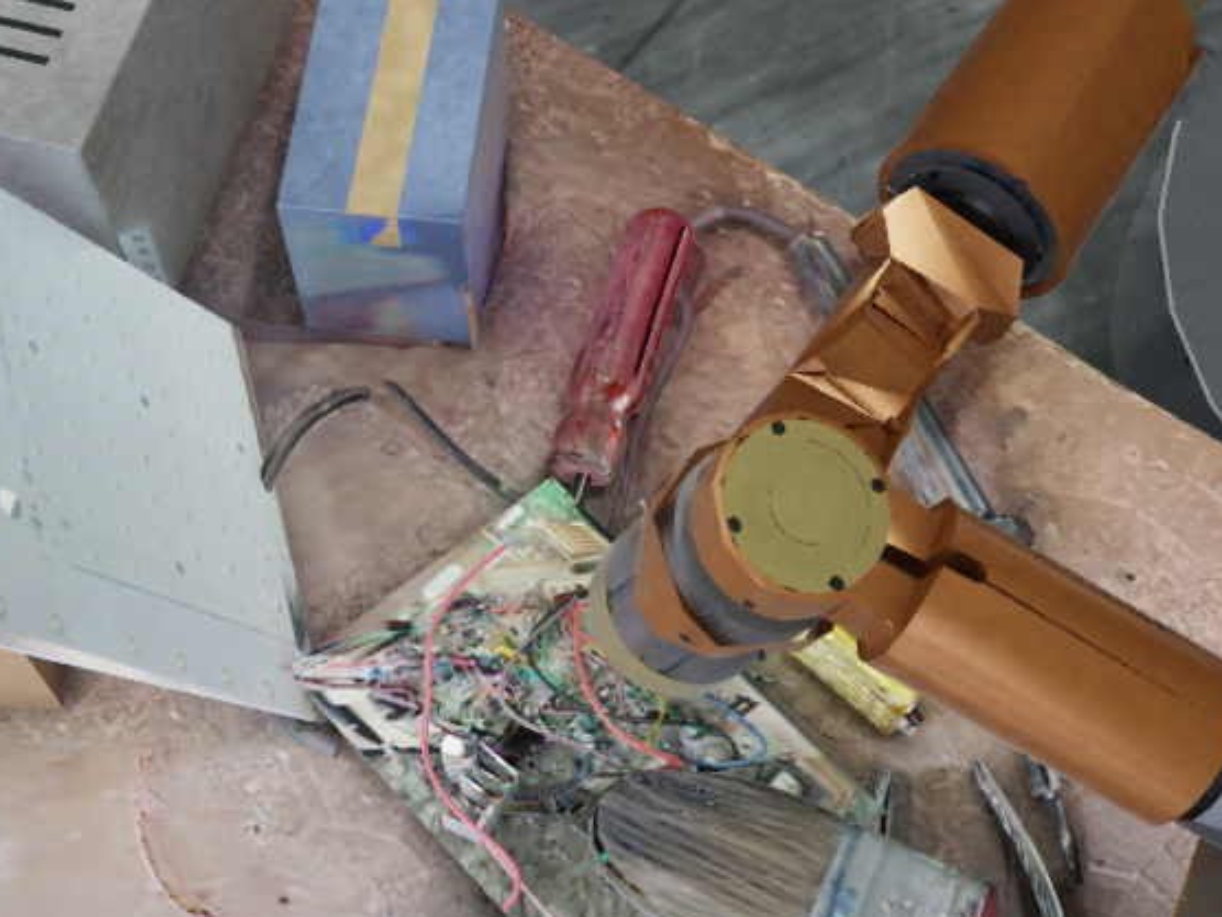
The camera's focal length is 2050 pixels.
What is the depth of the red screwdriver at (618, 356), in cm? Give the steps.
Real size ≈ 10.9 cm
Opposite edges: (570, 483), (674, 210)
Apparent size = √((674 − 570)² + (483 − 210)²) = 292 px
Depth = focal length × real size ÷ apparent size = 2050 × 10.9 ÷ 292 = 76.5 cm
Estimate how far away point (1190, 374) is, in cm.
128.1
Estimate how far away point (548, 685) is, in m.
0.643
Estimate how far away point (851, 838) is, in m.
0.625
